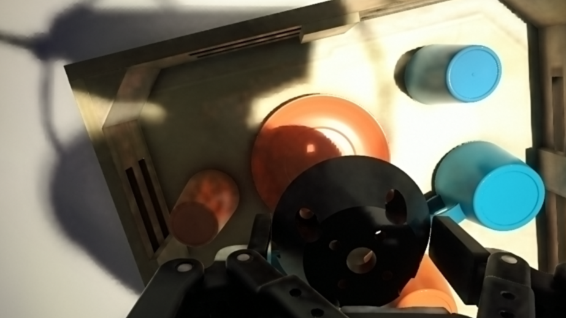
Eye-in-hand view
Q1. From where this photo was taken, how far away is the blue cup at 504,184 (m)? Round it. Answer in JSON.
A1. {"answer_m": 0.21}

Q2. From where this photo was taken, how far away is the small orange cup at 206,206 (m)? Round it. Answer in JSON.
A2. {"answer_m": 0.20}

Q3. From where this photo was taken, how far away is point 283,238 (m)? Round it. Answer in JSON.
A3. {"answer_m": 0.15}

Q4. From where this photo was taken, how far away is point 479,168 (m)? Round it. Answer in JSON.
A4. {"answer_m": 0.22}

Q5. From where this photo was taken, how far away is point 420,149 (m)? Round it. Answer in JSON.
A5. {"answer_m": 0.25}

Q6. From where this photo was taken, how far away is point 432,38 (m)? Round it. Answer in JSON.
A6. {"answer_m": 0.23}

